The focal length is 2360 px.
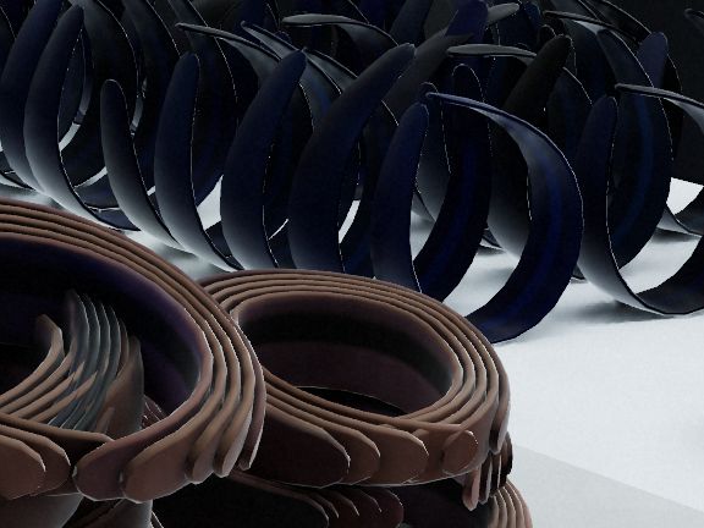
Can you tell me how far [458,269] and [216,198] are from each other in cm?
27.6

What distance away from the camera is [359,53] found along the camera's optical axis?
1574 mm

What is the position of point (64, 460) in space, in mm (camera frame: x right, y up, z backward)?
(-82, -56, -673)

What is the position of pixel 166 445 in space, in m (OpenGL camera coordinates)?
(-0.054, -0.053, -0.684)

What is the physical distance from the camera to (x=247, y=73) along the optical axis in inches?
60.95

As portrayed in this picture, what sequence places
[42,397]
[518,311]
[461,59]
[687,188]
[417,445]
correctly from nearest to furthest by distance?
1. [42,397]
2. [417,445]
3. [518,311]
4. [461,59]
5. [687,188]

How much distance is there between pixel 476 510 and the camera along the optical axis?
92.8 cm

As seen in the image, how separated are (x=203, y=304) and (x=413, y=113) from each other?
0.46 metres

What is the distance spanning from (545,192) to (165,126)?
0.21 metres

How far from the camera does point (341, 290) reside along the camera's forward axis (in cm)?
94.6

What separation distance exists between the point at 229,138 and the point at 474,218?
0.712 ft

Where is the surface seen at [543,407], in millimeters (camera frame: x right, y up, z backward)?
(92, -69, -1135)

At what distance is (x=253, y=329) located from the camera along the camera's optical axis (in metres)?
0.92

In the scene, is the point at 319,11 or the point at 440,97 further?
the point at 319,11

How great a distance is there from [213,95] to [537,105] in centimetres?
23.2

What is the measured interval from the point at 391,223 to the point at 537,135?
9.3 centimetres

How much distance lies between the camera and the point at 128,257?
76.4 centimetres

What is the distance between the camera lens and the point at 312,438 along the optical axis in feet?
2.70

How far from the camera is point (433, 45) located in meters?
1.46

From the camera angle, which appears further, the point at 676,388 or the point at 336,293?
the point at 676,388

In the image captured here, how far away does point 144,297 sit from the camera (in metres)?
0.75

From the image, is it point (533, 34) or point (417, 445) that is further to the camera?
point (533, 34)

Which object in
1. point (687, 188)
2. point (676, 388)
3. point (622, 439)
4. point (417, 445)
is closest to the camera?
point (417, 445)
